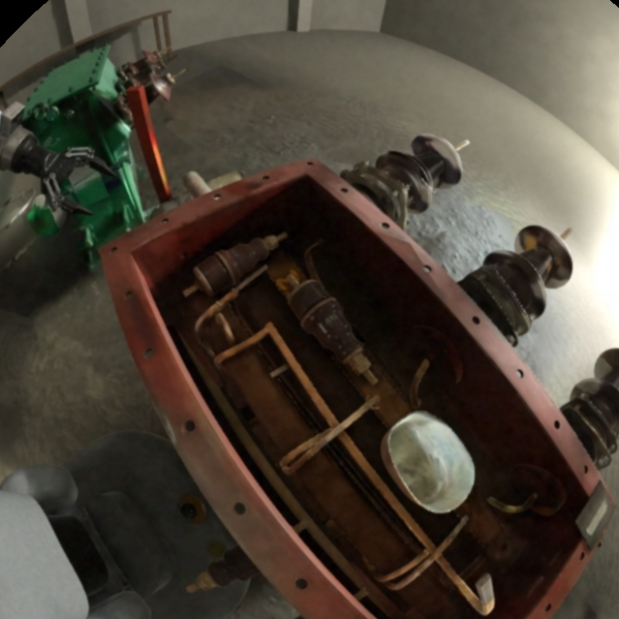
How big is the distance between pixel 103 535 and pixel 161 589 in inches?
6.91

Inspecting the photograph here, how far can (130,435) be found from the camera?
596 mm

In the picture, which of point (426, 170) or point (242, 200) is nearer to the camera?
point (242, 200)

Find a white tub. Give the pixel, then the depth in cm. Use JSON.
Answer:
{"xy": [417, 472], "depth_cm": 29.5}

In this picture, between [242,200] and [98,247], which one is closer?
[242,200]

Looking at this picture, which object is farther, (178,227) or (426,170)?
(426,170)

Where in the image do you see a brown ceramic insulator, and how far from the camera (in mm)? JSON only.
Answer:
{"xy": [244, 261], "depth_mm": 401}

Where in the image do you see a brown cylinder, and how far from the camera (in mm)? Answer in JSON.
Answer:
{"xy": [210, 273], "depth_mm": 376}

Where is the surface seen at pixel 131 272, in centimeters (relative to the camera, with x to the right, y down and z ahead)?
(-20.8, -4.6, 30.8)

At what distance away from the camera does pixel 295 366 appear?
13.21 inches

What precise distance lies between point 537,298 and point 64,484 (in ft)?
2.46

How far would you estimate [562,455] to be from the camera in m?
0.23

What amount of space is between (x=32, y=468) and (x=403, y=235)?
1.986 feet

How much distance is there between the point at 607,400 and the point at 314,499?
0.47 meters

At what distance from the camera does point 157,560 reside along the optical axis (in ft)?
1.29

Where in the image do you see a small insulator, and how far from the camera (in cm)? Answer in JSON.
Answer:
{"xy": [319, 323], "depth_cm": 34.6}

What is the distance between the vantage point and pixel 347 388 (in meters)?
0.35

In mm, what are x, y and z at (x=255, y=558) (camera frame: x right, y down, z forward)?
(-47, 195, 178)

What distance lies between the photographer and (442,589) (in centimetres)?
21.7

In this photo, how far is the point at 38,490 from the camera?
0.23 meters

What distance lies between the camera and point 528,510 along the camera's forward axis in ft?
0.99

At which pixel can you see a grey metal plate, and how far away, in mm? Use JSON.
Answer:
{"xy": [592, 529], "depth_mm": 169}
